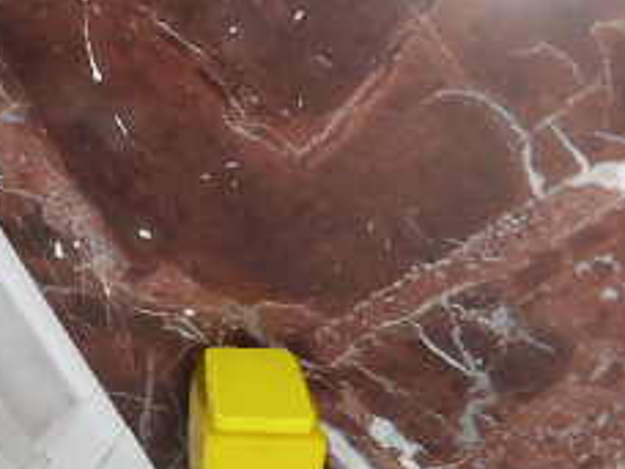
Prompt: Between point [357, 39] and the yellow toy brick at [256, 393], which is nearer the lens?
Response: Point [357, 39].

Prompt: Which is further into the scene, point [146, 50] or point [516, 157]?
Response: Point [516, 157].

Prompt: Find the distance between point [305, 407] and the yellow toy brick at [256, 393]. Answer in m.
Response: 0.013 meters.

Prompt: Distance of point [226, 300] from the lens in m?
Response: 0.182 meters.

Prompt: Not the pixel distance, the real one: how far is point [357, 39] from point [226, 300] in m?
Response: 0.083 meters.

Prompt: i need the depth for point [305, 407]
Answer in m.
Response: 0.174 meters.

